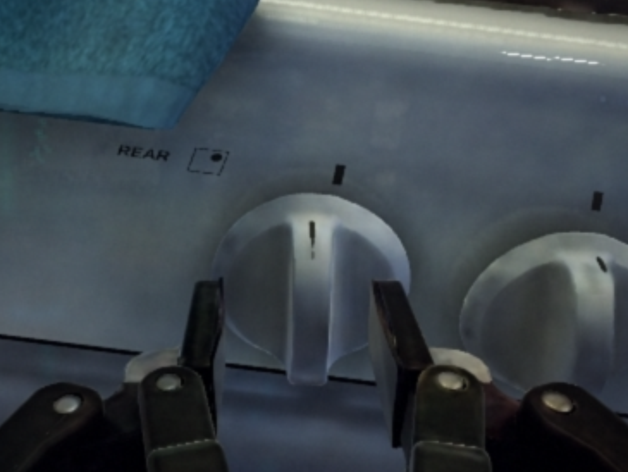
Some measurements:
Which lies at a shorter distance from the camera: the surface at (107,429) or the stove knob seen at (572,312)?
surface at (107,429)
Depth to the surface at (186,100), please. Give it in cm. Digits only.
14.5
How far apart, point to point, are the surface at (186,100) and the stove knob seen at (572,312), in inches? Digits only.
4.5
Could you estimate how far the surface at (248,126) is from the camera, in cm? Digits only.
18.7
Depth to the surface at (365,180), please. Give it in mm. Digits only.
194
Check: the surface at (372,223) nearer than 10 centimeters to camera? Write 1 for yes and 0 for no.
0
